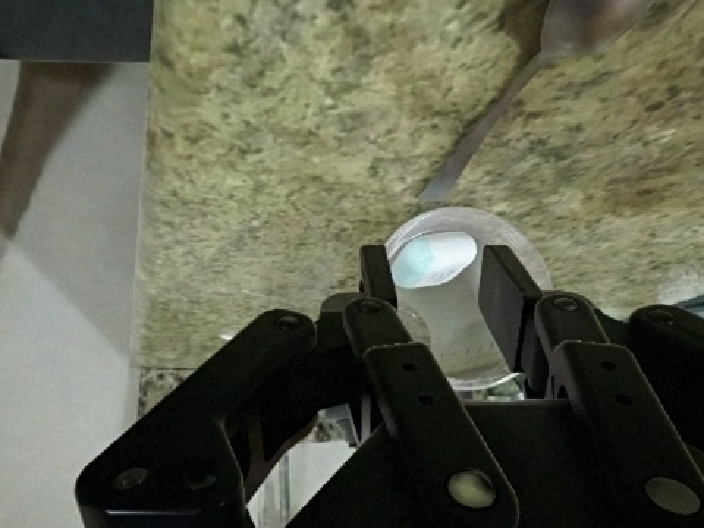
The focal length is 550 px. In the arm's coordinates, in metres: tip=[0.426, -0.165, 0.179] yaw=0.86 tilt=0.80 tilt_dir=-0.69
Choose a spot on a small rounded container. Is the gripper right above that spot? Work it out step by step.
Small rounded container: pixel (440, 261)
Going straight down, the gripper lands at: (409, 56)
Offset right in the picture: about 0.031 m
Offset up in the picture: about -0.139 m
Picture right, in the arm's axes = (cos(yaw), sin(yaw)) = (cos(0.86), sin(0.86)) = (0.652, 0.758)
Picture up, in the arm's axes = (-sin(yaw), cos(yaw)) = (-0.758, 0.652)
Move = offset right * picture right + offset up * picture up = 0.031 * (0.652, 0.758) + (-0.139) * (-0.758, 0.652) = (0.126, -0.067) m
Target = tip + move = (0.426, -0.165) + (0.126, -0.067) = (0.552, -0.232) m
Distance to move = sqrt(0.126^2 + (-0.067)^2) = 0.143 m
Lined up (within 0.02 m)? 0.143 >= 0.02, so no
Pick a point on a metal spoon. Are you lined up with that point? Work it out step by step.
Metal spoon: pixel (565, 30)
Going straight down, the gripper lands at: (409, 56)
Offset right in the picture: about 0.044 m
Offset up in the picture: about 0.024 m
Picture right, in the arm's axes = (cos(yaw), sin(yaw)) = (cos(0.86), sin(0.86)) = (0.652, 0.758)
Picture up, in the arm's axes = (-sin(yaw), cos(yaw)) = (-0.758, 0.652)
Move = offset right * picture right + offset up * picture up = 0.044 * (0.652, 0.758) + 0.024 * (-0.758, 0.652) = (0.010, 0.049) m
Target = tip + move = (0.426, -0.165) + (0.010, 0.049) = (0.436, -0.116) m
Distance to move = sqrt(0.010^2 + 0.049^2) = 0.050 m
Lined up (within 0.02 m)? 0.050 >= 0.02, so no
